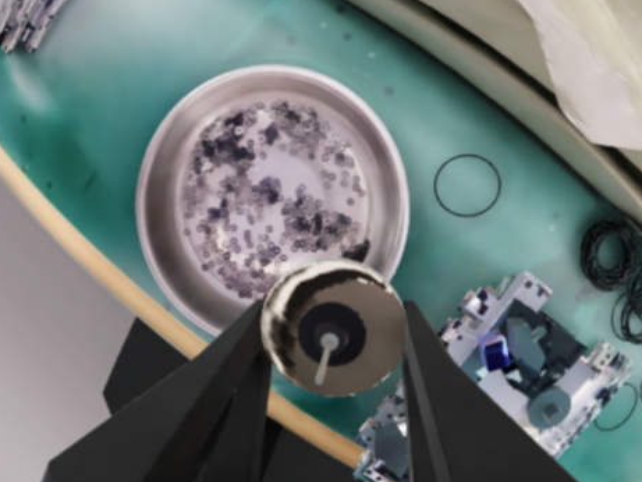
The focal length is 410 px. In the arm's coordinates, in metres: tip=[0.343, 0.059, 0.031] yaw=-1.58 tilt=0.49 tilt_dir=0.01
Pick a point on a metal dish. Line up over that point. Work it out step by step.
Metal dish: at (165, 234)
Going straight down, the gripper lands at: (353, 261)
Error right in the image ≈ -0.097 m
Error up in the image ≈ 0.015 m
Image right, in the arm's axes = (cos(yaw), sin(yaw)) = (cos(-1.58), sin(-1.58)) = (-0.009, -1.000)
Image up, in the arm's axes = (-sin(yaw), cos(yaw)) = (1.000, -0.009)
Move = error right * image right + error up * image up = -0.097 * (-0.009, -1.000) + 0.015 * (1.000, -0.009) = (0.016, 0.097) m
New position = tip + move = (0.343, 0.059) + (0.016, 0.097) = (0.359, 0.156) m
Length of the move = sqrt(0.016^2 + 0.097^2) = 0.098 m
Lined up to begin with (within 0.02 m)? 0.098 >= 0.02, so no
